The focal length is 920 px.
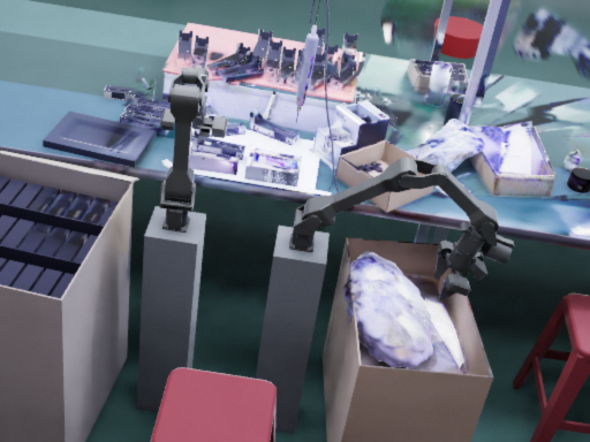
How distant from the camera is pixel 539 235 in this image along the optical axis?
2652 mm

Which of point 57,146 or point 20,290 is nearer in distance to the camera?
point 20,290

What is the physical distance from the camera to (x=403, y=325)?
2.493 m

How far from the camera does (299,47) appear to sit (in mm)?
3183

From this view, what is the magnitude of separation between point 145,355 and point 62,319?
1.610ft

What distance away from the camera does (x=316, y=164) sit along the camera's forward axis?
2.785 meters

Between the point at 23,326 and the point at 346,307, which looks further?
the point at 346,307

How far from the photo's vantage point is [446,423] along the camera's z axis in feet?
8.113

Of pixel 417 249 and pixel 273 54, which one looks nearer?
pixel 417 249

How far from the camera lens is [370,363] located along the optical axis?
251.0 cm

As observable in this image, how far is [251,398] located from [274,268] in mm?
351

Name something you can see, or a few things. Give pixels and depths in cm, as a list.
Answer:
- red stool (553, 420): 271.3 cm
- dark tray (82, 132): 273.7 cm

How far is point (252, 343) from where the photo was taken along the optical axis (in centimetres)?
307.6

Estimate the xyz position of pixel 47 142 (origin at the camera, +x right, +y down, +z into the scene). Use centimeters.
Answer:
(-71.5, -22.8, 266.1)

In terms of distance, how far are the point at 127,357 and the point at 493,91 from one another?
63.43 inches

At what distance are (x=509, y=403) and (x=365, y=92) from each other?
3.727ft

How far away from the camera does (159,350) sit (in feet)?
8.620

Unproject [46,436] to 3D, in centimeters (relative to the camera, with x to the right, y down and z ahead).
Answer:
(-65.9, 57.3, 244.2)
